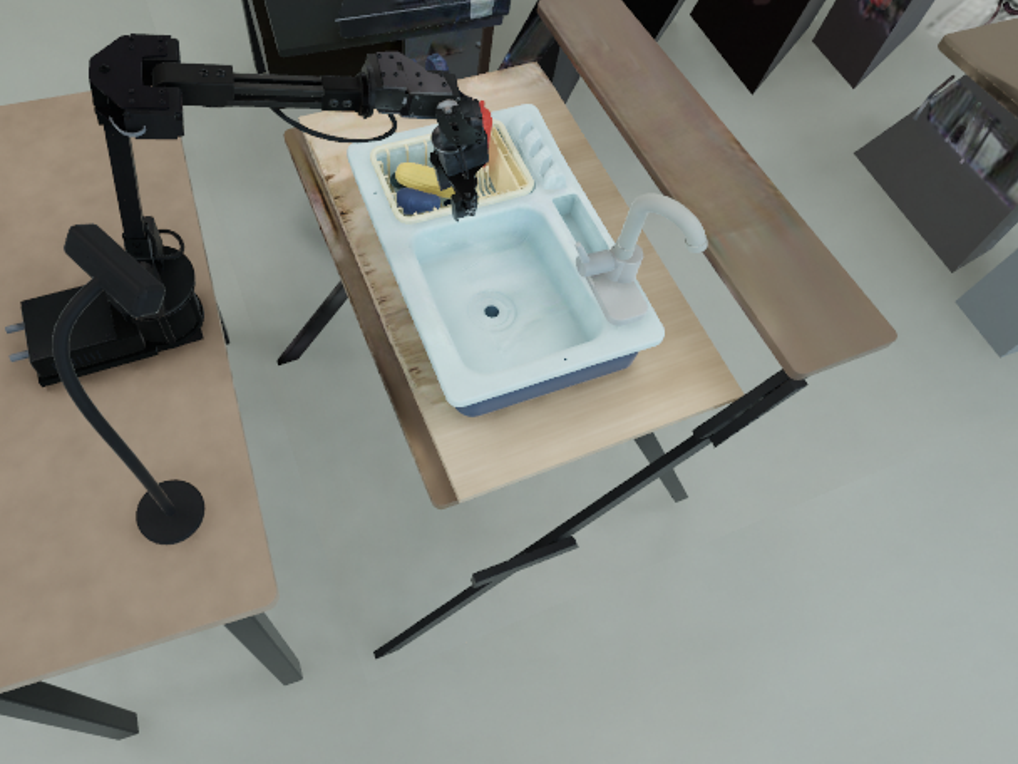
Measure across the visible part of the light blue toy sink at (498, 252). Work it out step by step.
Real size: about 31.6 cm
Edges: (398, 286), (667, 196)
Apparent size = sqrt((667 - 398)^2 + (286 - 196)^2) = 284 px
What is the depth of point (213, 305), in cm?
100.8
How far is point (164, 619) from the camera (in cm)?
82.2
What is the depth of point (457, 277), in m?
1.002
